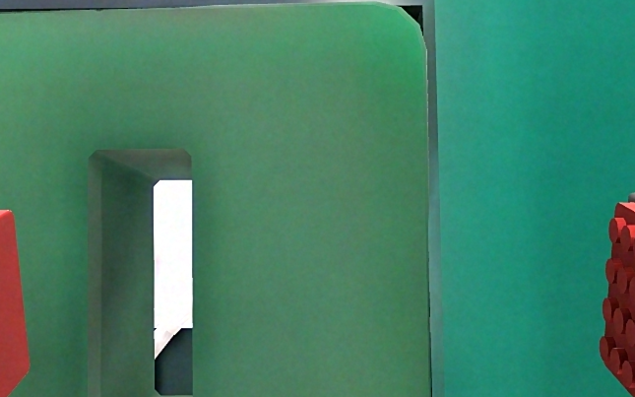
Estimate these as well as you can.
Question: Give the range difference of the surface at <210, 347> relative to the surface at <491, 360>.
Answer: -7.1 centimeters

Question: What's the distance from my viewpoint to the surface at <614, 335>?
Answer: 9.9 centimeters

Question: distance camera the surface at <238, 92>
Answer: 14.6 centimeters

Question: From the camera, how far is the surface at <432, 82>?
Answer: 14.6 centimeters

